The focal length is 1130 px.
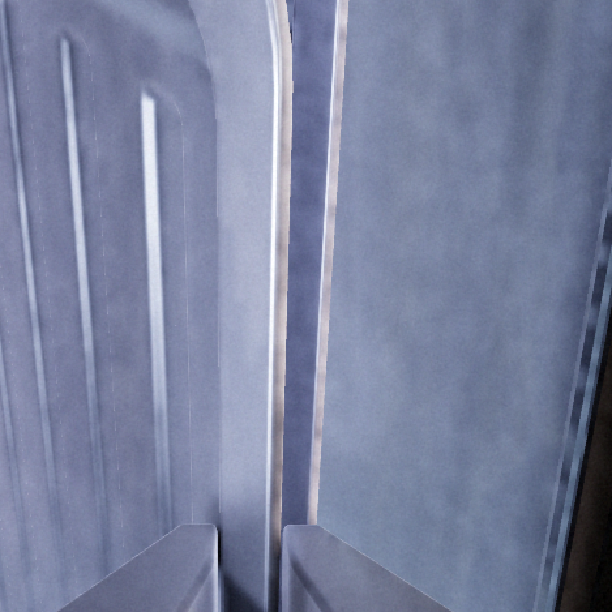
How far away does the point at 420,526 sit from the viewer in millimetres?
235

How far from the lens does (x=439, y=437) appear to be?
22.2 cm

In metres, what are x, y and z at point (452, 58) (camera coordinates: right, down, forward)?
(0.024, -0.042, 0.191)

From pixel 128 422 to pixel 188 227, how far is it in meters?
0.039

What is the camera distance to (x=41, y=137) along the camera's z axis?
0.460 feet

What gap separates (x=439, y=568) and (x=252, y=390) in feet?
0.509

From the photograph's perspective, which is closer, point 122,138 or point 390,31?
point 122,138

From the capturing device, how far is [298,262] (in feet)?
0.418

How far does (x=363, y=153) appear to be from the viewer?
220mm

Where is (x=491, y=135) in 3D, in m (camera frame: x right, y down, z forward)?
(0.030, -0.028, 0.187)

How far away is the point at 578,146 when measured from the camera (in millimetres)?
172

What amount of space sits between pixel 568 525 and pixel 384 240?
6.4 centimetres

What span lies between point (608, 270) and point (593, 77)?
2.8 centimetres

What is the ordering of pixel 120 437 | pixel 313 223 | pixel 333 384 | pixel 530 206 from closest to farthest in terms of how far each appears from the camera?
1. pixel 313 223
2. pixel 120 437
3. pixel 530 206
4. pixel 333 384

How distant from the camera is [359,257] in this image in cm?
23.0

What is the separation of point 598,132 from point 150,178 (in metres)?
0.080

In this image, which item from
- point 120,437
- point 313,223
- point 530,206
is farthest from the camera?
point 530,206

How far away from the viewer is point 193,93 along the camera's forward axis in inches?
3.94

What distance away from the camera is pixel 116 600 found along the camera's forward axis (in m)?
0.092

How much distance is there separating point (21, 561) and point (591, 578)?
0.106 meters

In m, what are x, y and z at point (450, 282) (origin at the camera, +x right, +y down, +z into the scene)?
(0.026, -0.004, 0.206)

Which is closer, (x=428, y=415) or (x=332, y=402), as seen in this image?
(x=428, y=415)
